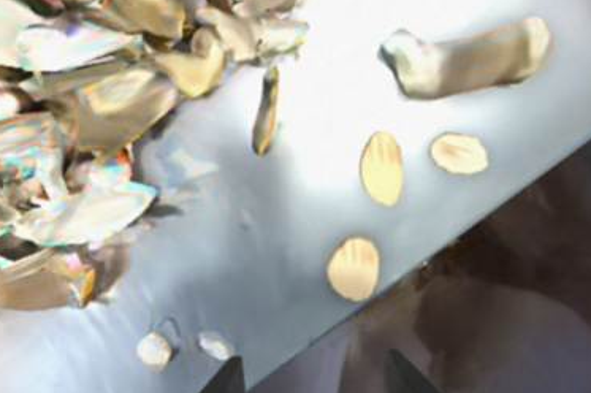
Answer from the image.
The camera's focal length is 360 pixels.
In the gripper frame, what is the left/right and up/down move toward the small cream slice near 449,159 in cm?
6.1 to the right and 4.2 up
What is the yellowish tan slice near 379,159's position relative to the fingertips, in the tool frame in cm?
3.1 to the right, 4.3 up and 7.3 forward
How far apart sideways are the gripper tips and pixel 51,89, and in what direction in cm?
9.1 to the left
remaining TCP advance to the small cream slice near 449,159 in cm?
7.2
